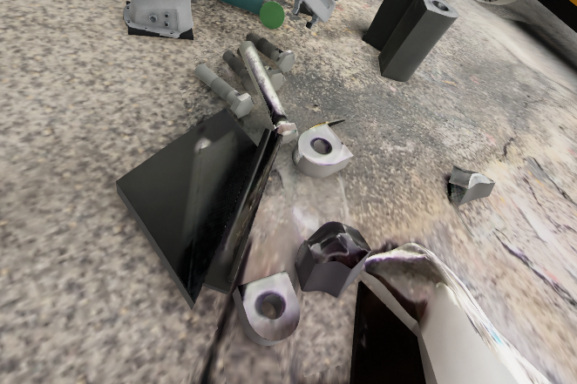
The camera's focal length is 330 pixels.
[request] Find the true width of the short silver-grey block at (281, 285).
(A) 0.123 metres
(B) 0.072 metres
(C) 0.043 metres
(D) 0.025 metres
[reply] (A) 0.123 metres
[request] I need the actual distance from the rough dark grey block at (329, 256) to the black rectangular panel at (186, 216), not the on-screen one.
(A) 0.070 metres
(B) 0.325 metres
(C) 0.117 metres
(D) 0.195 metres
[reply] (B) 0.325 metres
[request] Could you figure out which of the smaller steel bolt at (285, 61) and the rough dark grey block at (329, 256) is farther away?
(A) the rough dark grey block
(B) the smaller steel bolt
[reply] (B) the smaller steel bolt
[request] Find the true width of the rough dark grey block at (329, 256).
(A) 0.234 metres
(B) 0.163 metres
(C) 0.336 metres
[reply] (B) 0.163 metres
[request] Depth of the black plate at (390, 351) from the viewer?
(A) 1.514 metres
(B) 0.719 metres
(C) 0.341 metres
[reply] (B) 0.719 metres
